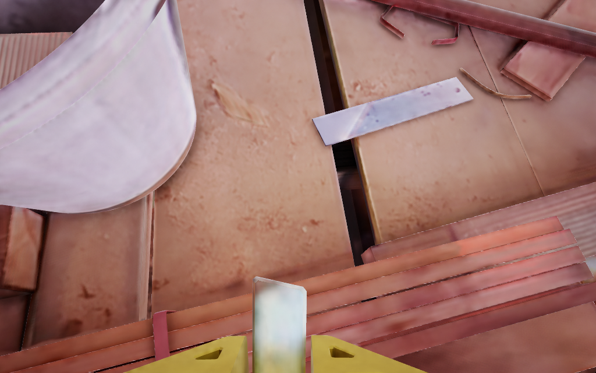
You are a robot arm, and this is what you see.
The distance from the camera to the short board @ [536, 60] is 0.43 m.
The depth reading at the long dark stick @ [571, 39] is 0.43 m.
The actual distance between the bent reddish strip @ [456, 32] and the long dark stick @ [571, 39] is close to 0.14 m.
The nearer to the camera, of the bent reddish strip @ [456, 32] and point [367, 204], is point [367, 204].
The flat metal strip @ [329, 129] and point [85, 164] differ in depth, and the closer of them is point [85, 164].
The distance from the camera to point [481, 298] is 0.21 m.
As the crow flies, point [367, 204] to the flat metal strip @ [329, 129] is 0.09 m.
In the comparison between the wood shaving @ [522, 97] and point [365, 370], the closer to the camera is point [365, 370].
